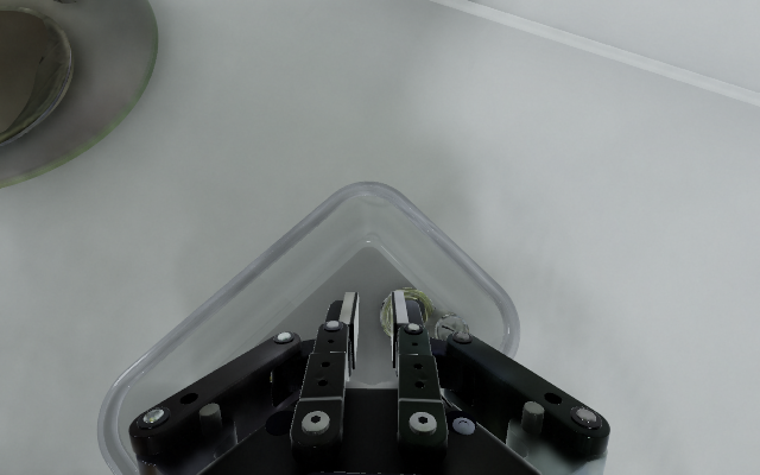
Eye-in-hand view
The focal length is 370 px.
Prompt: Which is nearer the gripper: pixel (534, 213), or pixel (132, 24)?
Response: Pixel (534, 213)

Prompt: my fingertips and pixel (432, 328): how far apart?
Response: 1.6 inches

